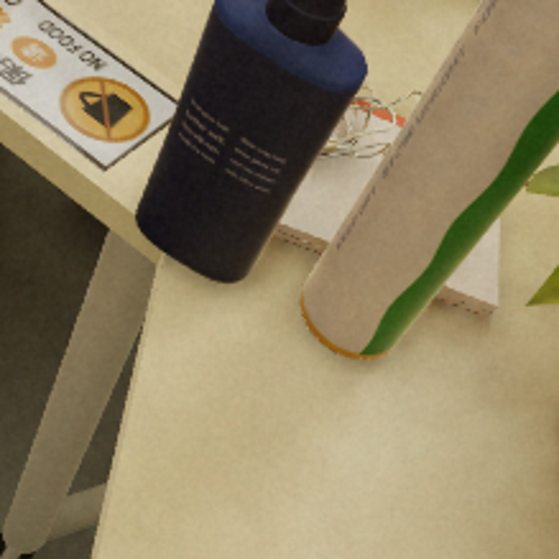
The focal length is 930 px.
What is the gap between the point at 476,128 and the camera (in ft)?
1.327

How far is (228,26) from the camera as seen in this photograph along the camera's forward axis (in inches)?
16.63

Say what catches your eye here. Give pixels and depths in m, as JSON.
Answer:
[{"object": "dark blue pump bottle", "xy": [282, 62], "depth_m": 0.419}, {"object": "white printed card", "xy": [21, 37], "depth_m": 0.609}]

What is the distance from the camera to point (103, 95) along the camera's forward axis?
604 mm

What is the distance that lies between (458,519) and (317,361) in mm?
117

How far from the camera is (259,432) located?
1.641 ft

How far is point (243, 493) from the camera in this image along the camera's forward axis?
1.567ft

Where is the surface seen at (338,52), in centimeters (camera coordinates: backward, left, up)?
(-42.4, -2.7, 10.6)

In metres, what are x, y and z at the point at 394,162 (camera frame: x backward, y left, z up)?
(-0.454, -0.057, 0.058)

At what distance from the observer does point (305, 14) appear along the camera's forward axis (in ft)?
1.322

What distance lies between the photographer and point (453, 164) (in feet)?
1.386

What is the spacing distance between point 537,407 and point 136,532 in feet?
0.861

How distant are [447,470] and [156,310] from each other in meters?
0.186

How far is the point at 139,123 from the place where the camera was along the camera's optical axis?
600 millimetres

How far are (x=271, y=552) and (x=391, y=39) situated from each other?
0.452 metres
